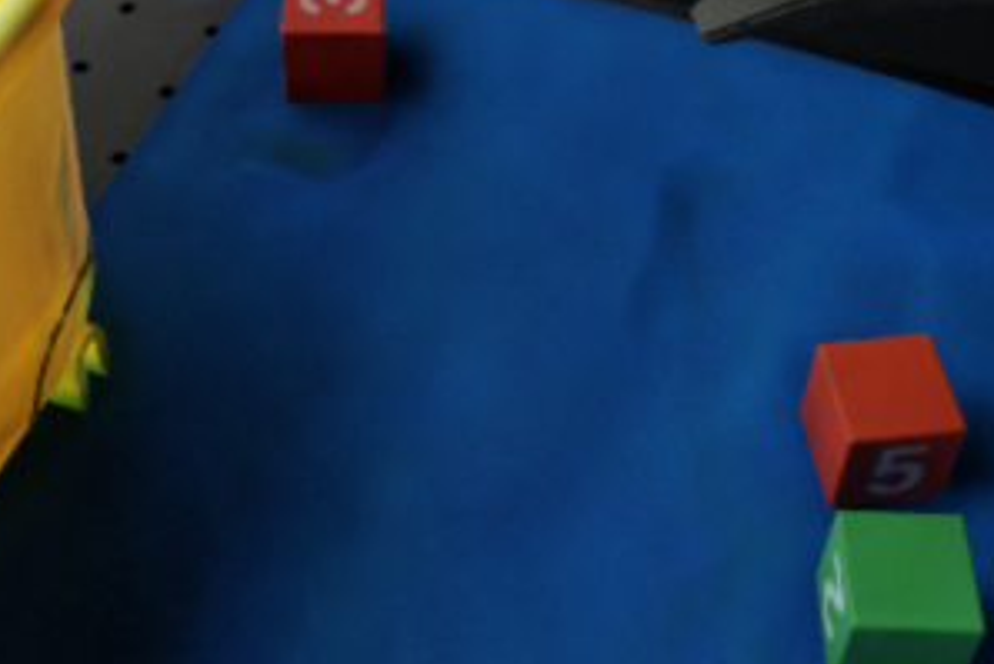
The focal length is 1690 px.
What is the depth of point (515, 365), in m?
0.448
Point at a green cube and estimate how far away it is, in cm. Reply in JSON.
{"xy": [908, 588], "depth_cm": 37.6}
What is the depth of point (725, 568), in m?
0.412
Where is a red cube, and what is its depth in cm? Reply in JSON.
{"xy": [885, 442], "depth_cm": 40.5}
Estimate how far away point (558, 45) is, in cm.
53.1
